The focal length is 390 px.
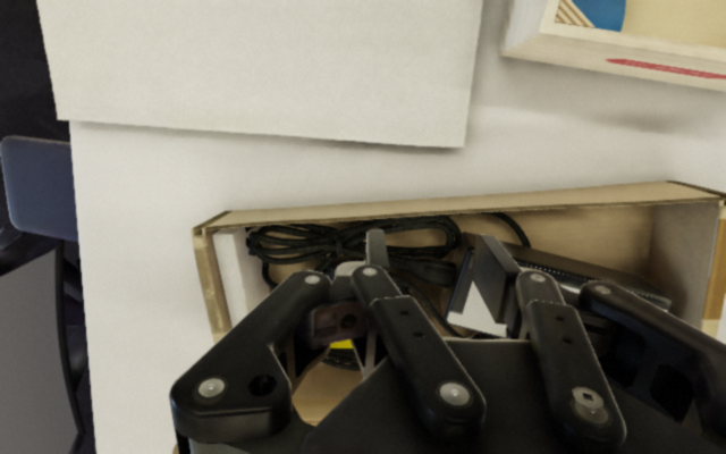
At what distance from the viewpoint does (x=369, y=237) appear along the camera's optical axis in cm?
15.8

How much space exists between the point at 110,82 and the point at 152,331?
166mm

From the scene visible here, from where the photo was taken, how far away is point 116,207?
248mm

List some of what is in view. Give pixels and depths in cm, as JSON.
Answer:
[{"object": "black power adapter cable", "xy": [435, 313], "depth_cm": 21.3}]

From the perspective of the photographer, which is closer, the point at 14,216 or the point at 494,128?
the point at 494,128

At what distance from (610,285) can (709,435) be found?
0.163 ft

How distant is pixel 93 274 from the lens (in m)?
0.26

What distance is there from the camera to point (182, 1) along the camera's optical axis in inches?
7.72

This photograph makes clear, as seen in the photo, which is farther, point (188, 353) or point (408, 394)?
point (188, 353)

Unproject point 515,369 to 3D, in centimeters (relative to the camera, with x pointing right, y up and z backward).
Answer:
(3.5, -3.3, -9.0)

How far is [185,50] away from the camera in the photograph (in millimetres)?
203

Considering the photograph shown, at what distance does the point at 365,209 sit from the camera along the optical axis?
0.21m

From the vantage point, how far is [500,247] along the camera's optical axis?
0.15m

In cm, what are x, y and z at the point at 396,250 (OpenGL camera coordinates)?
(2.0, -1.4, -22.9)

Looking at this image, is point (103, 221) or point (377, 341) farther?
point (103, 221)

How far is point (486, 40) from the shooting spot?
0.20 m

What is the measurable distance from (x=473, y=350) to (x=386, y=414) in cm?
3.1

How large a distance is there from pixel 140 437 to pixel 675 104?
42.3 centimetres
